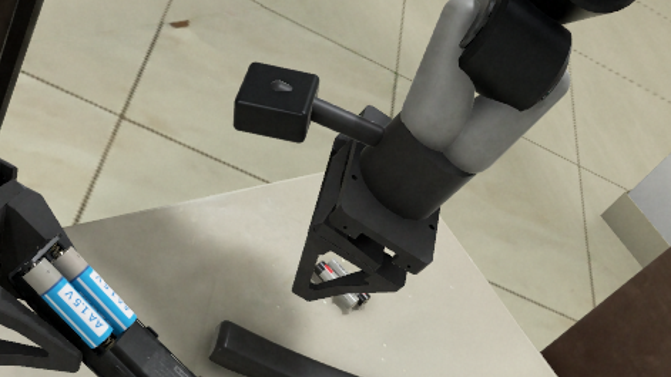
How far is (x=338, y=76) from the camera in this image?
2513mm

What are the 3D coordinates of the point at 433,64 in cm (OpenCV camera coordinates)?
(5.4, -6.7, 52.1)

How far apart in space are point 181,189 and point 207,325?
1.242m

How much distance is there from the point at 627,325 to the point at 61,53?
1.494 m

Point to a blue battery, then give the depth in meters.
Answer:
[99, 327], 0.469 meters

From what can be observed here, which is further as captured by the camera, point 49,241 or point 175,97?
point 175,97

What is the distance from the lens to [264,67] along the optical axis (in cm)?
55.6

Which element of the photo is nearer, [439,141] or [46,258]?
[46,258]

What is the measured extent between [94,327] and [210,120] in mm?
1726

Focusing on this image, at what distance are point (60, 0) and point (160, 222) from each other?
1.521 meters

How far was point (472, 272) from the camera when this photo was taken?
971 millimetres

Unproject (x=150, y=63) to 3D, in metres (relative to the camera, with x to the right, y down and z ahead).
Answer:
(-0.419, -0.284, 2.202)

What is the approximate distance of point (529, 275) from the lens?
2350 millimetres

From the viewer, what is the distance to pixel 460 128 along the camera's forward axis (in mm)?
526

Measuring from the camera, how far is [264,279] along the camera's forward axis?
835 millimetres

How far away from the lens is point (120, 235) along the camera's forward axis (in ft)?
2.603

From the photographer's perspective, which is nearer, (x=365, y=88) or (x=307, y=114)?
(x=307, y=114)

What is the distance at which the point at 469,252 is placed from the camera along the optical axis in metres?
2.298
